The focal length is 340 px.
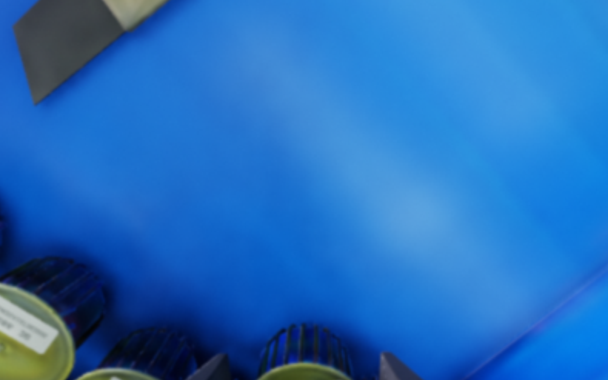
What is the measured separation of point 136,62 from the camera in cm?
9.7

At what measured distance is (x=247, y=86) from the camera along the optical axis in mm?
98

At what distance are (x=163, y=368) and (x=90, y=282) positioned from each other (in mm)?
36

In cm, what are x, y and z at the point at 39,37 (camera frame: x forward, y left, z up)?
(9.5, 6.9, 3.9)

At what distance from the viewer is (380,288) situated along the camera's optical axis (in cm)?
11.3

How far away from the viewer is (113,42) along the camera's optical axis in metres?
0.095

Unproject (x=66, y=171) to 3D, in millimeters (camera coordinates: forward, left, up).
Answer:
(105, 71, 5)

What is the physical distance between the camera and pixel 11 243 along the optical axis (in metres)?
0.111

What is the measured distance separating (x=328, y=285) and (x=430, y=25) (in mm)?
82

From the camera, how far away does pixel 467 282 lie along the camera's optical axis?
0.112m

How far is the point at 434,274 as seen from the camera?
4.39 inches

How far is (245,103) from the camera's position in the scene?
0.100 meters

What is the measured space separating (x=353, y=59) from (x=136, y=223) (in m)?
0.082

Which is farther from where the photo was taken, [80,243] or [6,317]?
[80,243]

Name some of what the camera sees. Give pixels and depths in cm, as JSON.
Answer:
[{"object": "coil", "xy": [293, 371], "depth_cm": 9.1}]

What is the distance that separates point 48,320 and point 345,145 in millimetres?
92
